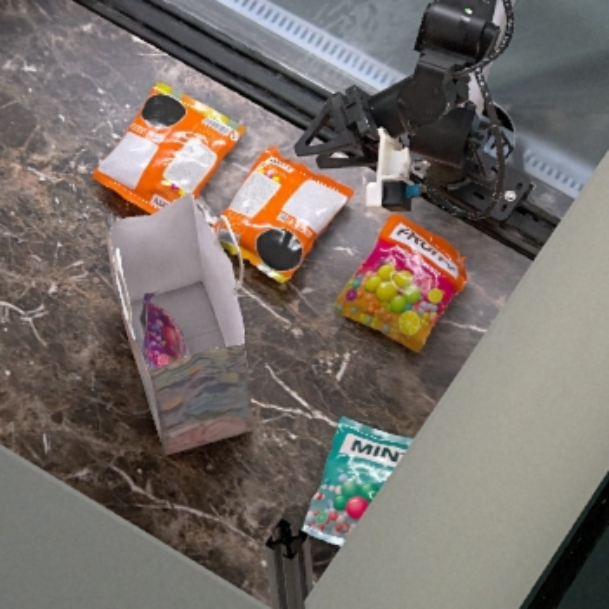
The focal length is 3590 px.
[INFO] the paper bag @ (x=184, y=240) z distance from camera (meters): 4.25
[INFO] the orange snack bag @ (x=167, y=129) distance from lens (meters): 4.42
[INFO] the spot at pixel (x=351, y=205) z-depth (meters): 4.41
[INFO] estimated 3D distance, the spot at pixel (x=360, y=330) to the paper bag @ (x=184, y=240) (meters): 0.25
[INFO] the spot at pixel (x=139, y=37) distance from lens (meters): 4.52
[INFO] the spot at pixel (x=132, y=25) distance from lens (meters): 4.53
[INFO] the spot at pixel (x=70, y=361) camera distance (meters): 4.34
